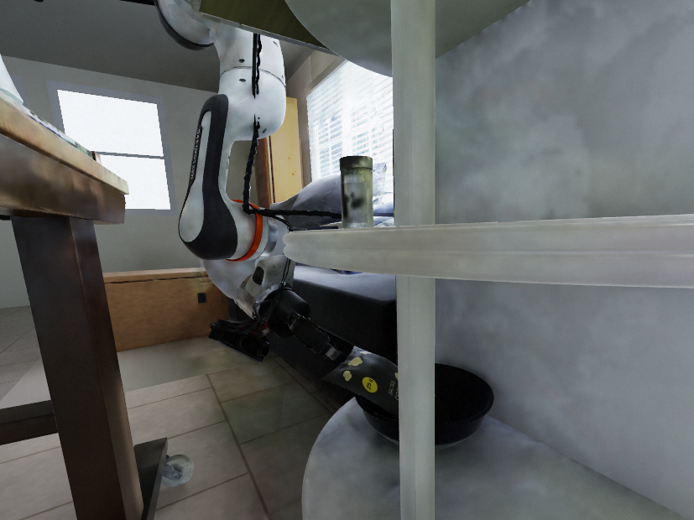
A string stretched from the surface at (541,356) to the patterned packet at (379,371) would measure 202mm.
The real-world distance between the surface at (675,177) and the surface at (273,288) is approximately 518mm.
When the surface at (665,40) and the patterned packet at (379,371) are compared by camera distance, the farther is the patterned packet at (379,371).
